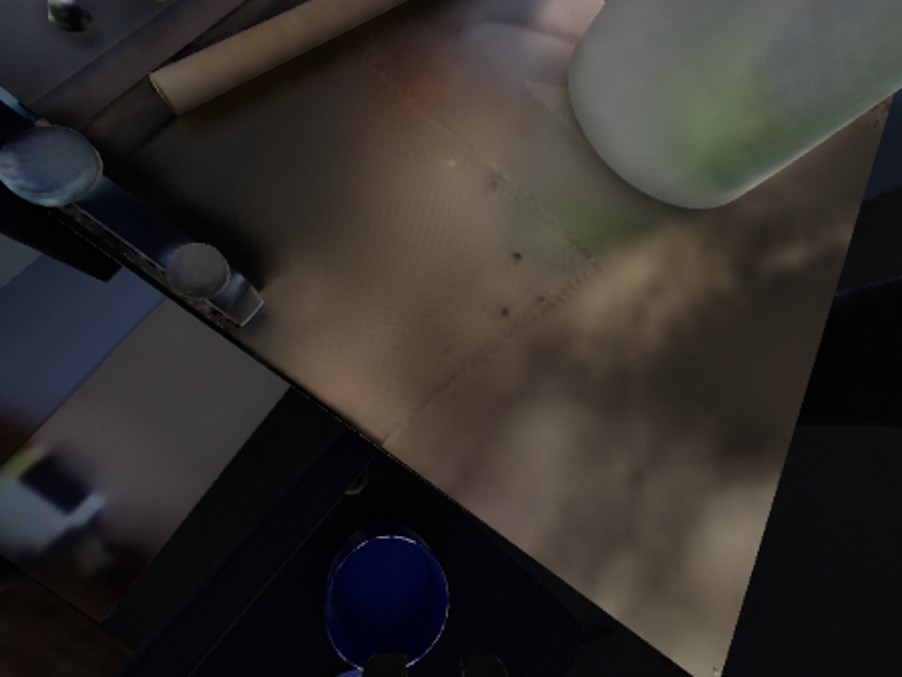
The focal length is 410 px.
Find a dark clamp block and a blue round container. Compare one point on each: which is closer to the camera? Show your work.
Dark clamp block: at (103, 203), depth ≈ 10.6 cm
Blue round container: at (392, 593), depth ≈ 44.6 cm
Compare the depths: 10.6 < 44.6
Closer to the camera: dark clamp block
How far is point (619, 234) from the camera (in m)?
0.163
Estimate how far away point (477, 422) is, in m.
0.132
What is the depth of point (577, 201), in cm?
16.3
